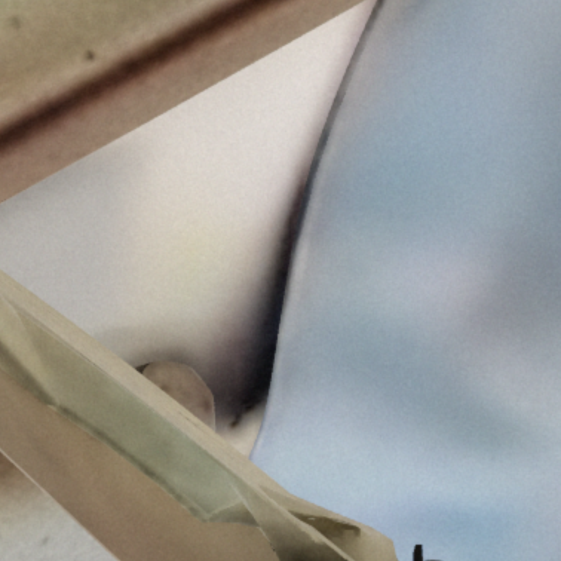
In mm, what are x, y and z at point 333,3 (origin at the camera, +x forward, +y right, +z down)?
(264, 12, -62)

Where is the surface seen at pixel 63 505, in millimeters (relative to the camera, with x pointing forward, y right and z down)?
(197, -36, 37)

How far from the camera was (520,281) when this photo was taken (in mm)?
323

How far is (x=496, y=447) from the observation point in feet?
1.11

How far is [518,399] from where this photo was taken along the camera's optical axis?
33.3cm

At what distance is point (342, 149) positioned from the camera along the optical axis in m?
0.29

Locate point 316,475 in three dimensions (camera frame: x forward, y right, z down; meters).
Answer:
(0.324, 0.010, 0.053)

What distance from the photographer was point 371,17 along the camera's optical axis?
0.906 ft

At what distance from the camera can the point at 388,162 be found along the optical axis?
298 mm

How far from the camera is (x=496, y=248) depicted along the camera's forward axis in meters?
0.32

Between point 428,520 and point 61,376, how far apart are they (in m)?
0.26

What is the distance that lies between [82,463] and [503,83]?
0.557 ft

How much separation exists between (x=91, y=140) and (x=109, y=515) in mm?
100

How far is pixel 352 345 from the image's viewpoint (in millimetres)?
312

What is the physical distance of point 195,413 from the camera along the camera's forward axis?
29.7cm

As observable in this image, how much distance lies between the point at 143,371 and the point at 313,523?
187 millimetres
